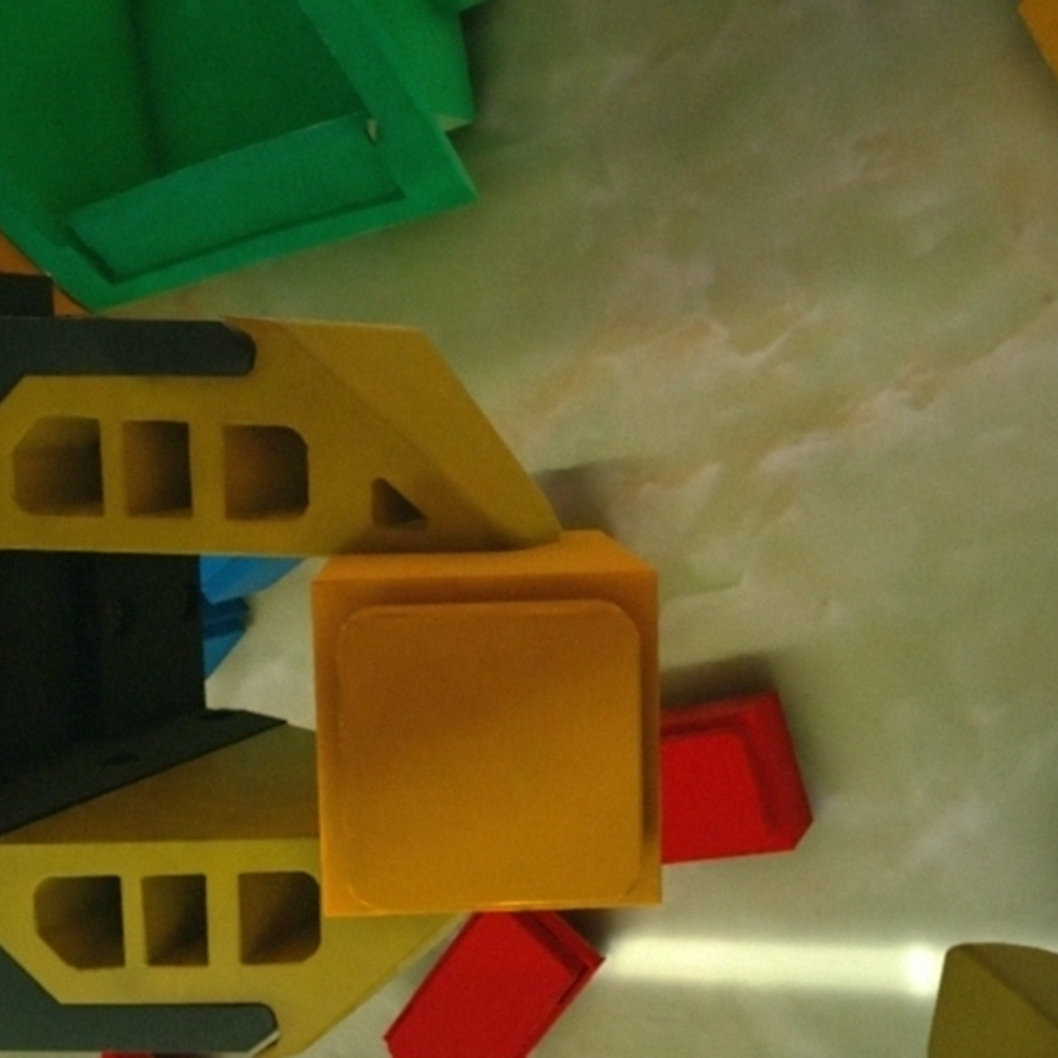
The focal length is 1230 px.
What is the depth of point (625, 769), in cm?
10.8
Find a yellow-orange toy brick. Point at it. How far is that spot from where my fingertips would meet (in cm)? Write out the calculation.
Where the fingertips would meet: at (447, 1024), depth: about 9.5 cm
Yellow-orange toy brick: at (493, 749), depth: about 10.8 cm
Forward = object depth - fingertip depth = 10.8 - 9.5 = 1.3 cm
Right of the fingertips: about 0.4 cm
Down from the fingertips: about -1.9 cm
Total distance = sqrt(forward^2 + right^2 + down^2) = sqrt(1.3^2 + 0.4^2 + (-1.9)^2) = 2.3 cm
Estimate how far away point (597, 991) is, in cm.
31.6
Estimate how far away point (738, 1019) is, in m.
0.298
